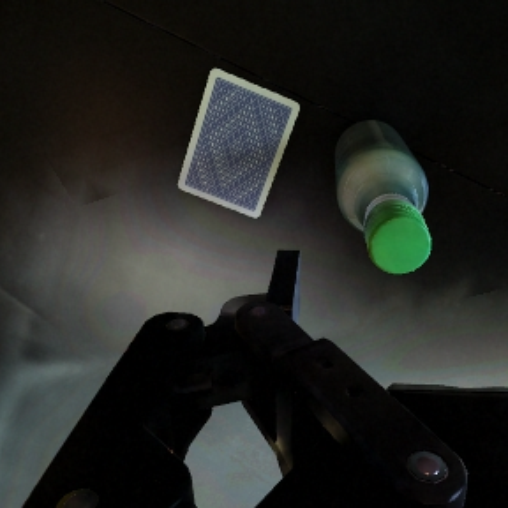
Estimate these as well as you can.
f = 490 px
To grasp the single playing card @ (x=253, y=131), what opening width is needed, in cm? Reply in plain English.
The single playing card @ (x=253, y=131) measures 6.3 cm across.
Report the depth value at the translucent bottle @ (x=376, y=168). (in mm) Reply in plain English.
The translucent bottle @ (x=376, y=168) sits 240 mm from the camera.
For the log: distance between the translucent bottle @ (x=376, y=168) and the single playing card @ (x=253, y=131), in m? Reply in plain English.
The Euclidean distance from the translucent bottle @ (x=376, y=168) to the single playing card @ (x=253, y=131) measures 0.130 m.
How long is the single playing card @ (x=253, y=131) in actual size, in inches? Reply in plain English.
The estimated length of the single playing card @ (x=253, y=131) is 3.5 in.
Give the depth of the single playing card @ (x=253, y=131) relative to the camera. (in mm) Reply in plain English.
Relative to the camera, the single playing card @ (x=253, y=131) sits at a depth of 340 mm.
